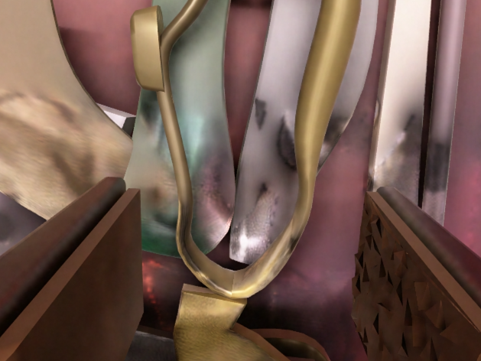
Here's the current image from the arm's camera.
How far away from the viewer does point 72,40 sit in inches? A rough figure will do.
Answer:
4
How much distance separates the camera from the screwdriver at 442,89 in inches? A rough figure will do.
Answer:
4
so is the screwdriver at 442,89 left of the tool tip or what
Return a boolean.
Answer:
False
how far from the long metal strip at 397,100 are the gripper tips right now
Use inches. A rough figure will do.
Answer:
2
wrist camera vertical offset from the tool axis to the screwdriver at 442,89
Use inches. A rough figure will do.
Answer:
up: 1
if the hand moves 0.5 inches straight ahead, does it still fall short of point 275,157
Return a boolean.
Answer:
True
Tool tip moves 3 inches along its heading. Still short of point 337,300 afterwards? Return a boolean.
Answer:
False
